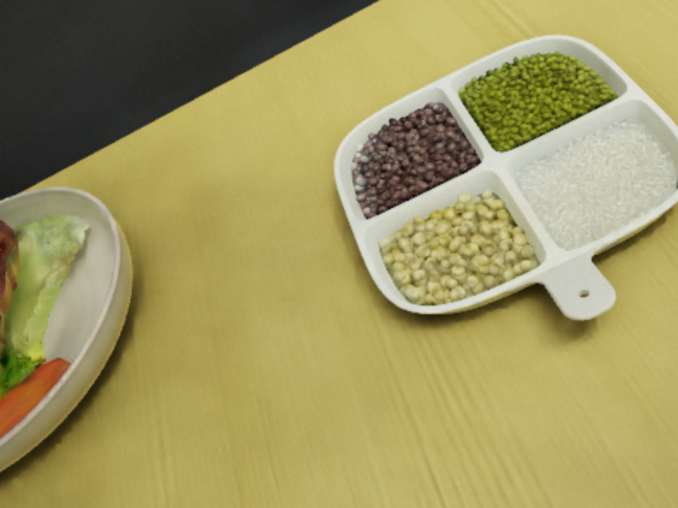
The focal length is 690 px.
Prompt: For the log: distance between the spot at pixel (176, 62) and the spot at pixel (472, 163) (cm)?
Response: Roughly 33.8cm

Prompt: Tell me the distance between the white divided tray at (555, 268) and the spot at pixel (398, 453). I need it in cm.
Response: Roughly 10.7cm

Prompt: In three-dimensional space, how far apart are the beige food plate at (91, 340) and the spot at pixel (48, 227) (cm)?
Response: Roughly 15.1cm

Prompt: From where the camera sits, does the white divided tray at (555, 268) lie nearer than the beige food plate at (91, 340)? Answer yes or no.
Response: Yes

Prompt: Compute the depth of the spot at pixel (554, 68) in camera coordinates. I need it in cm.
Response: Roughly 38.6cm

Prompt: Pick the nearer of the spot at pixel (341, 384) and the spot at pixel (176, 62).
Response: The spot at pixel (341, 384)

